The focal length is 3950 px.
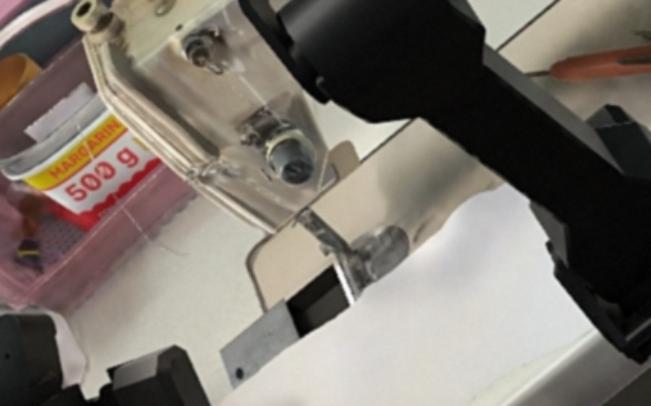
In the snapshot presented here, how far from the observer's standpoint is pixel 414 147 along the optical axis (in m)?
2.353

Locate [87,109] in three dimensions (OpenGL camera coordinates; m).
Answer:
(-0.147, 0.058, -2.443)

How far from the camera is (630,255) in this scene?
1941 millimetres

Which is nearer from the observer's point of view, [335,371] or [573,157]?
[573,157]

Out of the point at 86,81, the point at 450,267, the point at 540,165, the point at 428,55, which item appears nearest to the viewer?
the point at 428,55

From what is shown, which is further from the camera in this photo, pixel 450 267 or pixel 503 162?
pixel 450 267

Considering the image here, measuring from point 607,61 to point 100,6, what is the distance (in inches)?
11.56

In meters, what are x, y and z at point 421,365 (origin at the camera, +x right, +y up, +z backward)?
(0.053, -0.091, -2.216)

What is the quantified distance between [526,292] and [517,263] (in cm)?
2.7

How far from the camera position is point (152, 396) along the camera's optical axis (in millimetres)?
2221

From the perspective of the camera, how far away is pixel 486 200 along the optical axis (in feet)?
7.449

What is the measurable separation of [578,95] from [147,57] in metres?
0.269

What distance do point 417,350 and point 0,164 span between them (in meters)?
0.364

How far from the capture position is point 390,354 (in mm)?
2240

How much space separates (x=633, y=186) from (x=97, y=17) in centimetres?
40.3

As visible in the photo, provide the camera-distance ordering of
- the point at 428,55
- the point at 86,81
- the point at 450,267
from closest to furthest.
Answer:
the point at 428,55 → the point at 450,267 → the point at 86,81

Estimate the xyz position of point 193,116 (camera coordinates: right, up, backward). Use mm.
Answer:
(-73, 48, -2186)

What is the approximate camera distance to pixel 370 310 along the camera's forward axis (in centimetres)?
227.8

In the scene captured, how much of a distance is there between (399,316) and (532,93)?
42.9 centimetres

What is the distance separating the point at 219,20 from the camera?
2.158 m

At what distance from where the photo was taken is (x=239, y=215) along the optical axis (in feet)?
7.361

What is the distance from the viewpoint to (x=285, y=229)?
2390 millimetres

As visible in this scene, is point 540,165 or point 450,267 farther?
point 450,267
